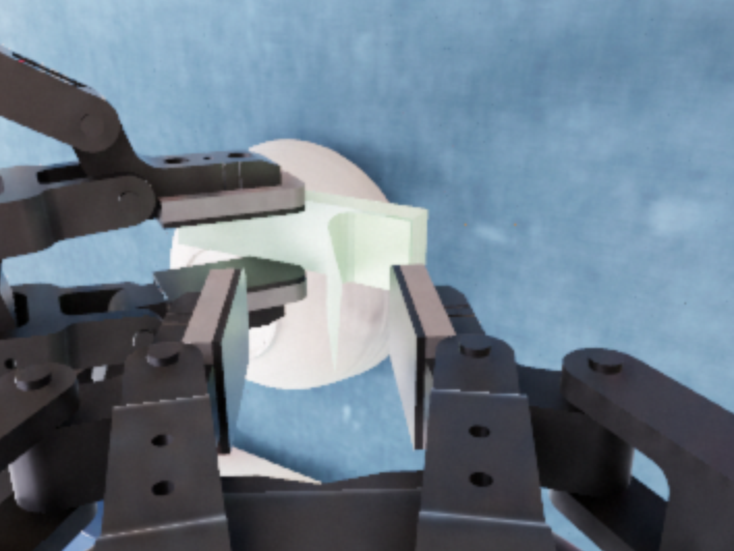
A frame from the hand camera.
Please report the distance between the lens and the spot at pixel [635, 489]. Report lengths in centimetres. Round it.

Estimated at 12 centimetres.

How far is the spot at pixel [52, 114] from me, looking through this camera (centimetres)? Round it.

Estimated at 15 centimetres.

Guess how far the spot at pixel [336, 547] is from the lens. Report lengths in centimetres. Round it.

The camera is 8 centimetres from the spot at pixel [336, 547].

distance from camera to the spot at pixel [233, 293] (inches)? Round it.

6 inches.

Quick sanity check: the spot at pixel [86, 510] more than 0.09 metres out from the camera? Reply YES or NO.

YES

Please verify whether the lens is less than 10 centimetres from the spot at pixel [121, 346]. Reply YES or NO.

NO

